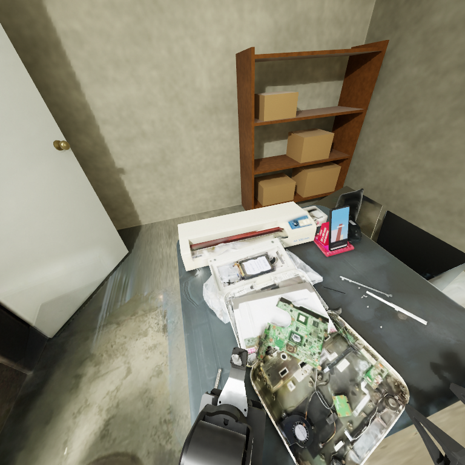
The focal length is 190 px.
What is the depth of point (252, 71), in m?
1.373
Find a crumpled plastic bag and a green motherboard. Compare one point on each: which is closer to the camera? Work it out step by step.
Crumpled plastic bag: at (211, 287), depth ~ 57.9 cm
Green motherboard: at (315, 329), depth ~ 47.8 cm
Compare the depths: 47.8 < 57.9
Closer to the camera: green motherboard
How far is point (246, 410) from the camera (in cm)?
28.8
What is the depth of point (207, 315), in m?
0.562
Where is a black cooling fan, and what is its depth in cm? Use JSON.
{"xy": [292, 425], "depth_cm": 36.4}
